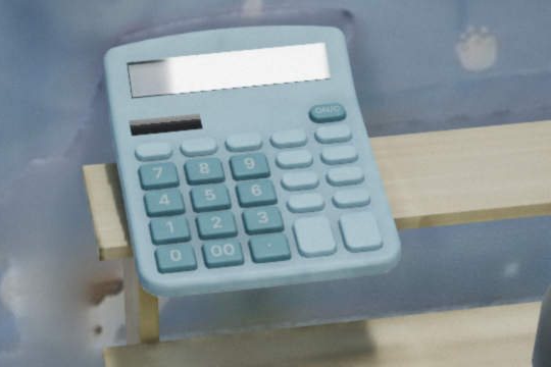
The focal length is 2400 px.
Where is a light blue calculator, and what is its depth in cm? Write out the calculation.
Position in the image: (271, 207)
Endpoints: (118, 173), (370, 142)
Span in the image = sqrt((370 - 118)^2 + (173 - 142)^2) = 254 px
Physical span: about 12.2 cm
Distance = focal length * physical span / span in the image = 2400 * 12.2 / 254 = 115.3 cm
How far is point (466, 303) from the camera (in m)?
1.326
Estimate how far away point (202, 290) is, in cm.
108.9
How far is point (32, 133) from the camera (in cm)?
120.6
